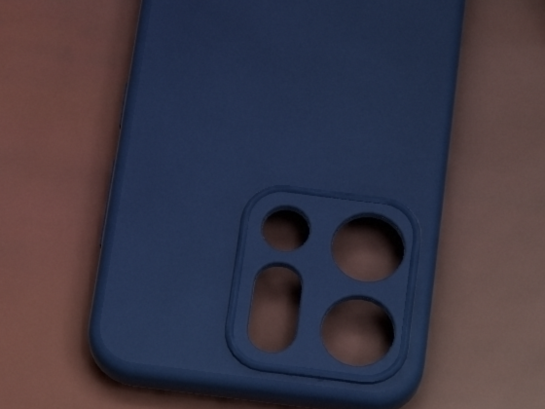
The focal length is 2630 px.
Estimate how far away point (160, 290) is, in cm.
57.1
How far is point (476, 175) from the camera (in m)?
0.594
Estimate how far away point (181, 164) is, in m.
0.582
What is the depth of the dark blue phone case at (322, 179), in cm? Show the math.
Physical span ≈ 7.3 cm
Opposite edges: (115, 155), (444, 193)
Apparent span = sqrt((444 - 115)^2 + (193 - 155)^2) = 331 px
Depth = focal length * physical span / apparent span = 2630 * 7.3 / 331 = 58.0 cm
